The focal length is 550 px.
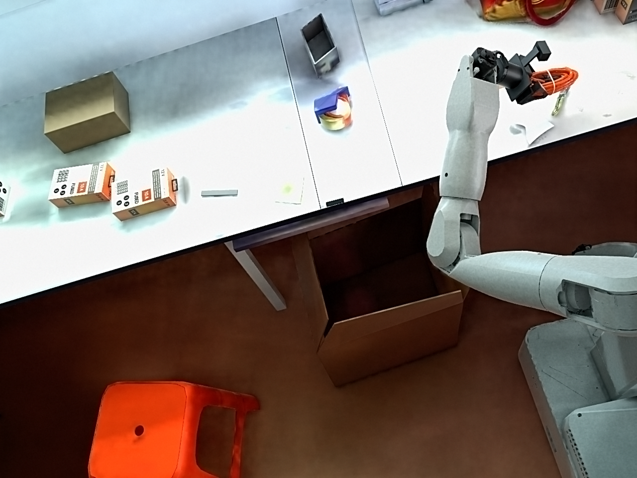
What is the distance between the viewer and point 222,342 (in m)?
2.172

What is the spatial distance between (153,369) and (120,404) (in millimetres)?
535

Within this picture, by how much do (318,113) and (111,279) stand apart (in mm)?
1347

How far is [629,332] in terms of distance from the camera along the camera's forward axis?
0.952 metres

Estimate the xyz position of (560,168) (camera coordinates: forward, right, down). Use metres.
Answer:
(2.223, 0.969, -0.284)

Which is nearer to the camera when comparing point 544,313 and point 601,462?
point 601,462

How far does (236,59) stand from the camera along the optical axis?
1.792 m

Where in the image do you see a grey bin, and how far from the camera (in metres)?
(328, 55), 1.641 metres

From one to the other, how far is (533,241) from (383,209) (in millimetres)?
591

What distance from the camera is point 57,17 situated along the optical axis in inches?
66.13

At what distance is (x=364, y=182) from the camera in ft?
4.873

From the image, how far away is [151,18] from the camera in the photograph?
1749mm

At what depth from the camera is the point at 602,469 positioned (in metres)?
1.410

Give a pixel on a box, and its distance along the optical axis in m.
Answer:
(61, 191), 1.616 m

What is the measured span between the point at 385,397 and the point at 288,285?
0.582m

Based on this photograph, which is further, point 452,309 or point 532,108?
point 452,309

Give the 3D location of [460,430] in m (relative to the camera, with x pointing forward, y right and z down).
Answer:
(1.861, 0.477, 0.642)

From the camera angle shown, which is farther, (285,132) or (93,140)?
(93,140)

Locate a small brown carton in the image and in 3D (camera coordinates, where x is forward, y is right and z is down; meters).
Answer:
(102,100), at (1.676, -0.654, -0.419)

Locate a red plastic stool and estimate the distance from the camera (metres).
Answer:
(176,432), 1.573 metres

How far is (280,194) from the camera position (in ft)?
4.978
